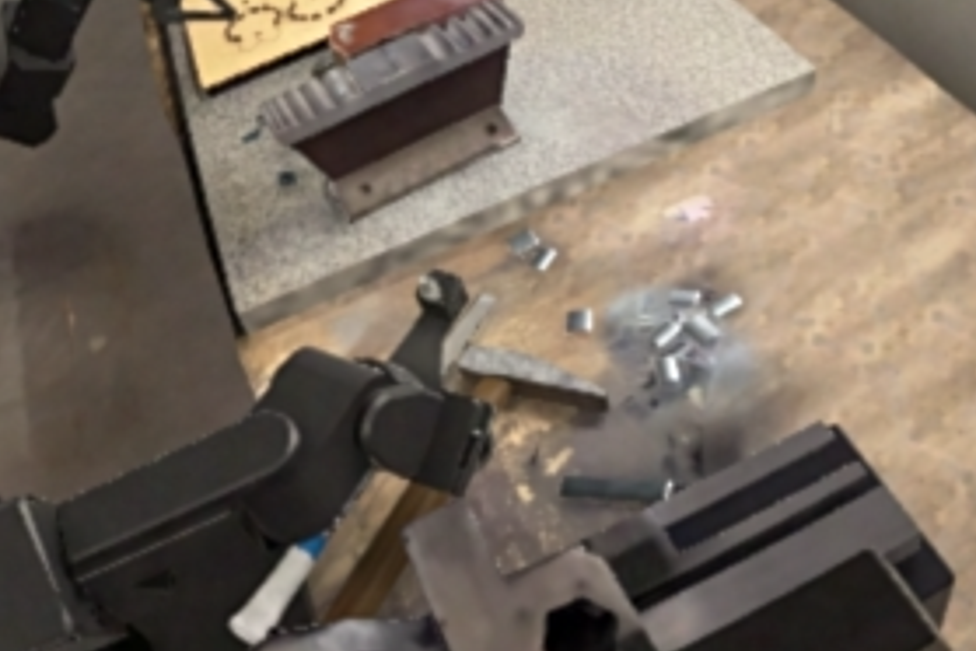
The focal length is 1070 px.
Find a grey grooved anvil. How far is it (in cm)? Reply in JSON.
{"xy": [428, 113], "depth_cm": 101.0}
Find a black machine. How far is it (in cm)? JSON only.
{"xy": [582, 649], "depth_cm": 54.0}
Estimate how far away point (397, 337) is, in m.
0.918
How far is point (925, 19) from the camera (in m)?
1.207
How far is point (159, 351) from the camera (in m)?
2.314
